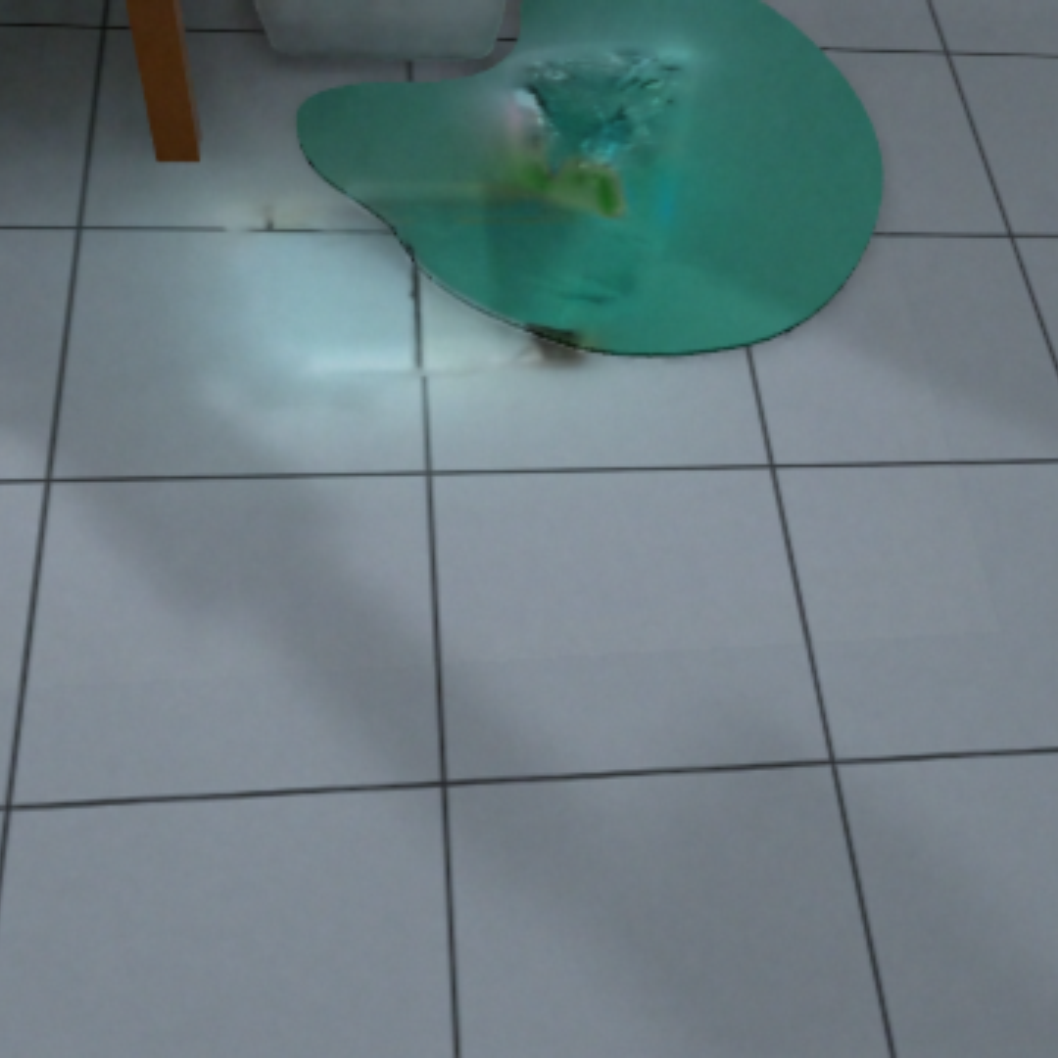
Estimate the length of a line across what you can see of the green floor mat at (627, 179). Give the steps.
True size ≈ 56.8 cm
Endpoints: (320, 179), (883, 179)
Apparent size = 883 - 320 = 563 px
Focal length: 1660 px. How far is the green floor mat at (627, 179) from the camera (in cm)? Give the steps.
Distance = focal length · true size / apparent size = 1660 · 56.8 / 563 = 167.5 cm
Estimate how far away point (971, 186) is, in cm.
174.8
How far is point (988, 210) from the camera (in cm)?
172.9
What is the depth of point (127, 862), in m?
1.17
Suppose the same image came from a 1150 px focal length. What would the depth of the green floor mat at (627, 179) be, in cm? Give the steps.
Distance = focal length · true size / apparent size = 1150 · 56.8 / 563 = 116.0 cm
